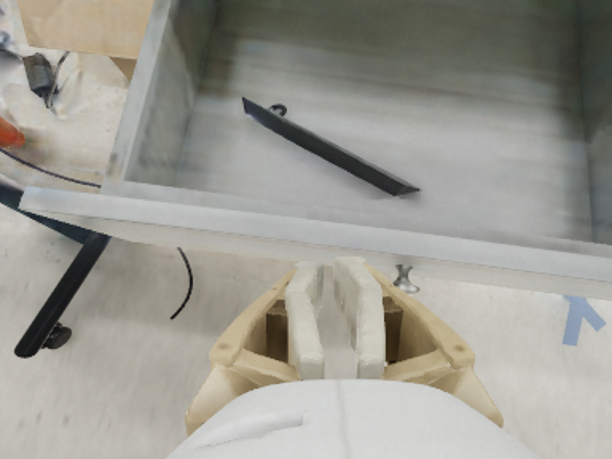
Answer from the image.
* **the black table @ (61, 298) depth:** 60.5 centimeters
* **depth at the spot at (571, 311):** 68.5 centimeters
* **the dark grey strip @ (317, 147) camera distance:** 34.0 centimeters
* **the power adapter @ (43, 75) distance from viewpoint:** 77.1 centimeters
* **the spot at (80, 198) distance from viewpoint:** 22.4 centimeters
